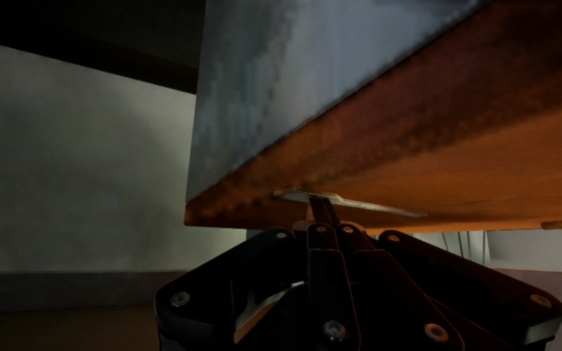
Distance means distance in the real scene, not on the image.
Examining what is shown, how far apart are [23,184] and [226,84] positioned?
68.9 cm

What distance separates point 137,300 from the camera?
18.25 inches

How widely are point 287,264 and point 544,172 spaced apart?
109 mm

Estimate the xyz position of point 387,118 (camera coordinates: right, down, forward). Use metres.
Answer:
(0.040, -0.021, 0.107)

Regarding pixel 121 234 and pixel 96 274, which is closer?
pixel 96 274

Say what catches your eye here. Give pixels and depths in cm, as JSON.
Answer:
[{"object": "flat utensil", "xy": [292, 191], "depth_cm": 15.2}]

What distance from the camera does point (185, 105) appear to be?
3.079 feet

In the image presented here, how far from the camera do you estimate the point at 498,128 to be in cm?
7.6

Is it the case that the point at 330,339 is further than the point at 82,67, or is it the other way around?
the point at 82,67

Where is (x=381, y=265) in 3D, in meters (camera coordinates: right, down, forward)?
(0.034, 0.030, 0.095)

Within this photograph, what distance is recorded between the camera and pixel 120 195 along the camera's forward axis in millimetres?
797

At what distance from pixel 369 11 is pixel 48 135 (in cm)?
89.9

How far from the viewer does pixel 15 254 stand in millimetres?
671

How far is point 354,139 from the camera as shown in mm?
122

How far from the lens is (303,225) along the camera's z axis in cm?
13.8

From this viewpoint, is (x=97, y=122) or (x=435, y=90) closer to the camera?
(x=435, y=90)

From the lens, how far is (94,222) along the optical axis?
0.756 m

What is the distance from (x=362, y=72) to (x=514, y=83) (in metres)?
0.061
